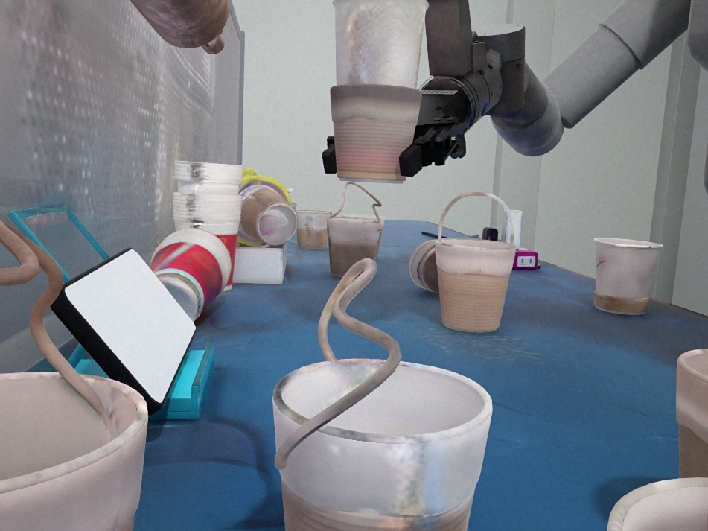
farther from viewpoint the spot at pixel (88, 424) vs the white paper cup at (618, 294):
The white paper cup at (618, 294).
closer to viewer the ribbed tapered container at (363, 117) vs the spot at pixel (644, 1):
The ribbed tapered container at (363, 117).
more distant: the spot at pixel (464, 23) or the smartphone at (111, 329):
The spot at pixel (464, 23).
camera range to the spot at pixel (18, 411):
6.9 inches.
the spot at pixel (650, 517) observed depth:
5.3 inches.
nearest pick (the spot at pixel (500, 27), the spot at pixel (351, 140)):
The spot at pixel (351, 140).
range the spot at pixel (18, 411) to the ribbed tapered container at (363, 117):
12.5 inches.
